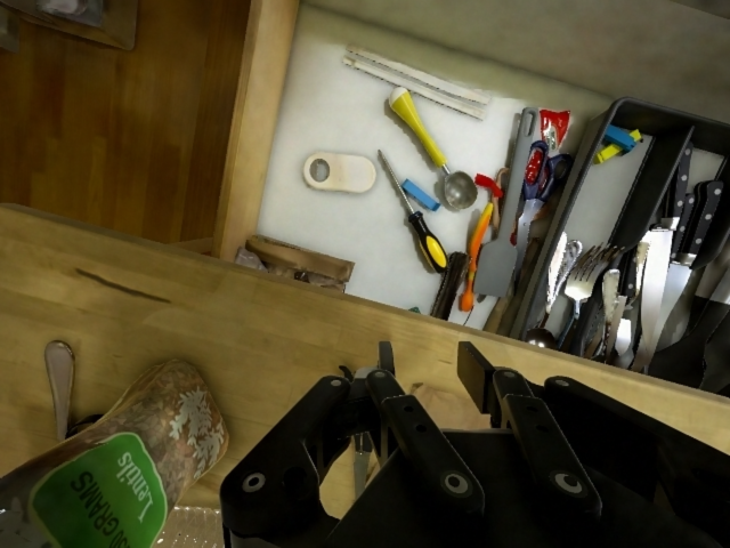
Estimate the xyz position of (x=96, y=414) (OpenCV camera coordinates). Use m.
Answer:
(-0.253, 0.133, 0.261)

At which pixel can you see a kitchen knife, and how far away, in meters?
[703, 204], 0.377 meters

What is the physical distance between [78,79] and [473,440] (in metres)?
1.629

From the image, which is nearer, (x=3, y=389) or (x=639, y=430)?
(x=639, y=430)

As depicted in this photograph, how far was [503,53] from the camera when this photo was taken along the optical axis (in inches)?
13.72

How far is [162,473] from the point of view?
18.4 centimetres

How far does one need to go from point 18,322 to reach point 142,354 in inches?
4.32

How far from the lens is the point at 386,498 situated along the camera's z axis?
0.216ft

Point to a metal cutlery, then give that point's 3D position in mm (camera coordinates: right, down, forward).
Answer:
(608, 290), at (351, 24, 399)

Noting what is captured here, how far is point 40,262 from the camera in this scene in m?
0.235

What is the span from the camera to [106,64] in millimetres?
1010

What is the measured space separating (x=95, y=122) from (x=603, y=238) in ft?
5.255

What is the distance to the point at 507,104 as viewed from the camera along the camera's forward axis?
1.240 ft

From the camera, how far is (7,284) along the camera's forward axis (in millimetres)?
239

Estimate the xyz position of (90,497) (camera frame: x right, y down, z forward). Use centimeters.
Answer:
(-14.3, 11.6, 14.4)

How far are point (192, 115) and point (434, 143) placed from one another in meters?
1.082

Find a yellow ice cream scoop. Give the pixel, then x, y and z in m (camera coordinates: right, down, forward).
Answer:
(400,102), at (0.046, -0.220, 0.355)

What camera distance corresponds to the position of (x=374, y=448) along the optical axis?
108 millimetres

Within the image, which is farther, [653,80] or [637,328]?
[637,328]

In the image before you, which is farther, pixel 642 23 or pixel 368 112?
pixel 368 112
